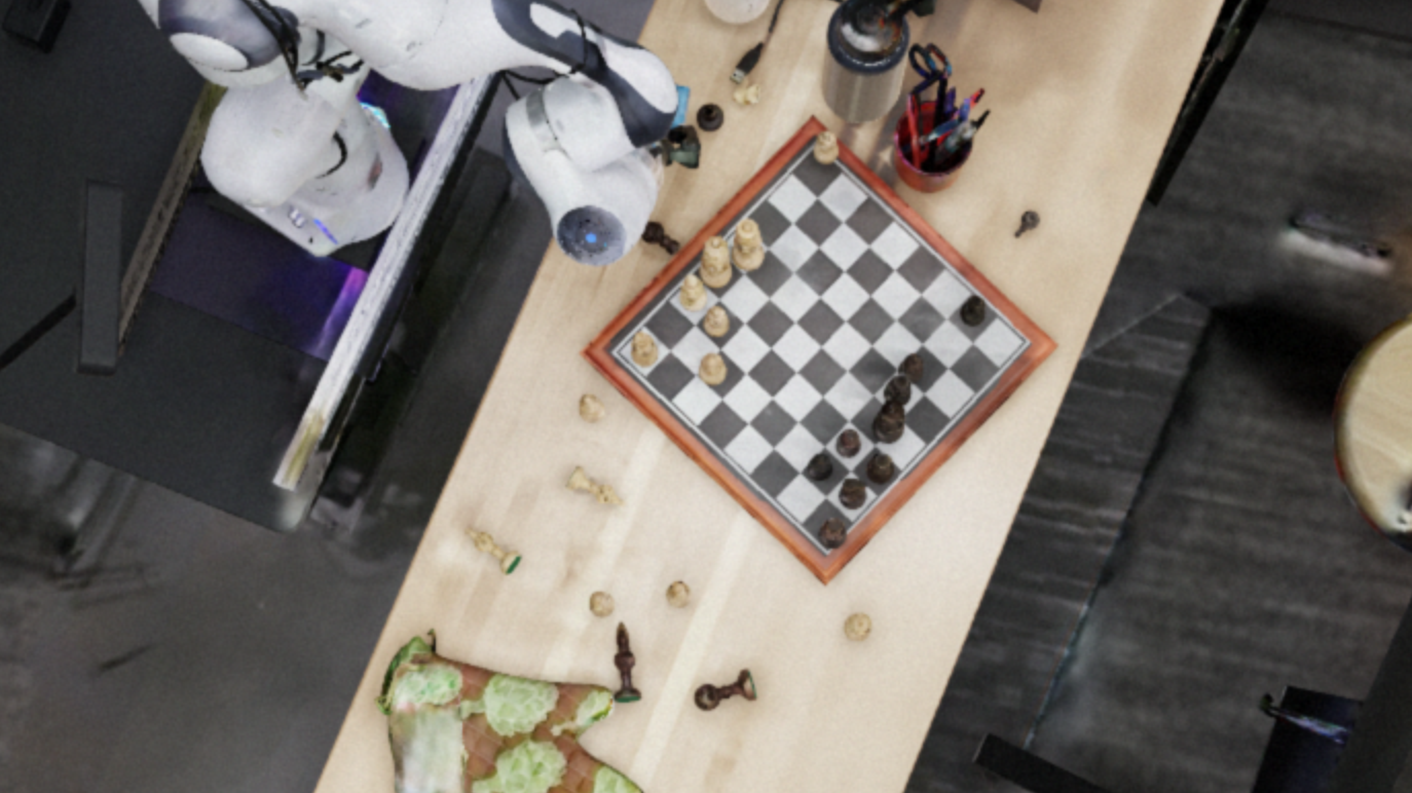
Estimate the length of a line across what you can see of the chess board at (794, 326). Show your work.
Real span ≈ 37.7 cm
Opposite edges: (698, 232), (940, 468)
Span in pixels = √((940 − 698)² + (468 − 232)²) = 338 px
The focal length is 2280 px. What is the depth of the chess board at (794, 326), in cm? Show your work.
Depth = focal length × real span ÷ span in pixels = 2280 × 37.7 ÷ 338 = 254.3 cm
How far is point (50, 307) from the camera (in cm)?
266.0
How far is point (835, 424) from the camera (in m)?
2.518
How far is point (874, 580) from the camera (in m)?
2.523
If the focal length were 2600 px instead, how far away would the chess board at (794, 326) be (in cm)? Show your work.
Depth = focal length × real span ÷ span in pixels = 2600 × 37.7 ÷ 338 = 290.0 cm
